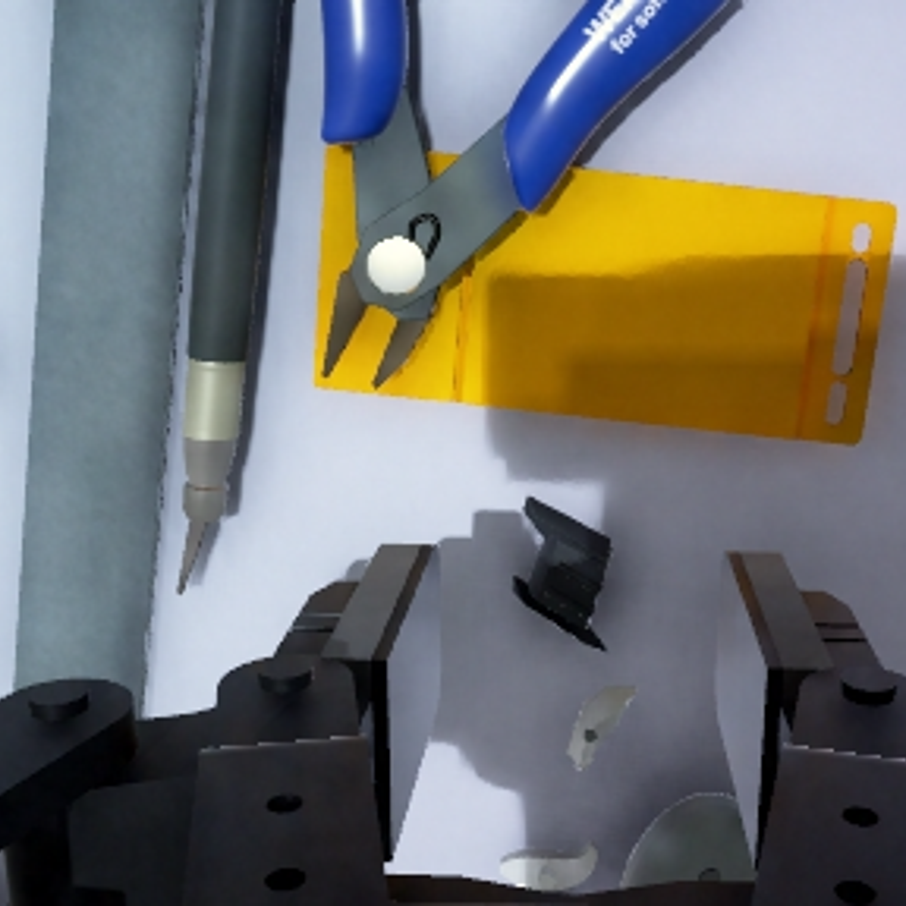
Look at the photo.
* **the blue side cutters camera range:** 18.4 cm.
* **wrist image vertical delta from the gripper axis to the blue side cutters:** Up: 4.8 cm.
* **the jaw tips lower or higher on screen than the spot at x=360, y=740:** Higher.
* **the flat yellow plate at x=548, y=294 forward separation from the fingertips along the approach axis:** 4.6 cm.
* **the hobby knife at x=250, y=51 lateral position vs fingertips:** Left: 4.6 cm.
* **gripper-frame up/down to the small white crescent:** Down: 5.9 cm.
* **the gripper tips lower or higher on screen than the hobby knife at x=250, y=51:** Lower.
